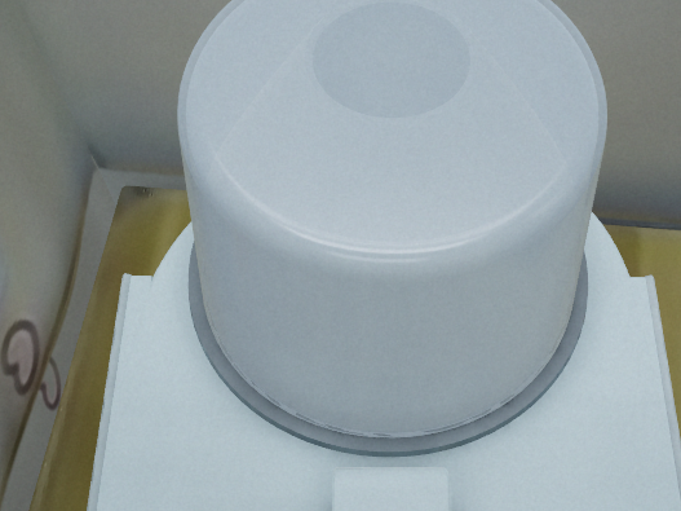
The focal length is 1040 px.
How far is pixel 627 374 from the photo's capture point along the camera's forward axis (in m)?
0.210

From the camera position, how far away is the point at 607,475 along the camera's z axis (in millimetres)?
198

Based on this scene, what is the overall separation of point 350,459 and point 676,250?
0.253 m

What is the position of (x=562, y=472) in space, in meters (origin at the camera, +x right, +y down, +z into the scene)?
(0.043, 0.042, 0.199)

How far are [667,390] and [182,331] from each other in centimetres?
10.0

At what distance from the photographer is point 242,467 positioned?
0.201 m

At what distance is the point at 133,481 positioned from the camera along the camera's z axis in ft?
0.656

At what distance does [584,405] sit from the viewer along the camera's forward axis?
20.6 centimetres

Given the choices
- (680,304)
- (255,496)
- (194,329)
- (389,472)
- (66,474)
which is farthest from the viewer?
(680,304)

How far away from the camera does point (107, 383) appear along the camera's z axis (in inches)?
8.32

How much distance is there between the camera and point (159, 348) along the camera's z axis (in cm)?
21.6

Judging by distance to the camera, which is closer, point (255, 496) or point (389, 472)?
point (389, 472)

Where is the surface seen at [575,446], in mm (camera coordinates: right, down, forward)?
(46, 37, 201)

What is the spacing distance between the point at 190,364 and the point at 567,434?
0.077 metres

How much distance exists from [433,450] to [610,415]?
0.036 metres

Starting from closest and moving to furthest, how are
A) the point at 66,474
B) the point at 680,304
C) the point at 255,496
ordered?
the point at 255,496 → the point at 66,474 → the point at 680,304

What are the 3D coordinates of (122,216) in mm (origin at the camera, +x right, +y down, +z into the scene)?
(-89, -16, 429)

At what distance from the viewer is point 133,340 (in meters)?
0.217

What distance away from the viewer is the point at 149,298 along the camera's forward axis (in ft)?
0.729

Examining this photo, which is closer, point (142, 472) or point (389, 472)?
point (389, 472)

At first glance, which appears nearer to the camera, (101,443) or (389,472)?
(389,472)

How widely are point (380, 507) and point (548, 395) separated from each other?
0.170ft
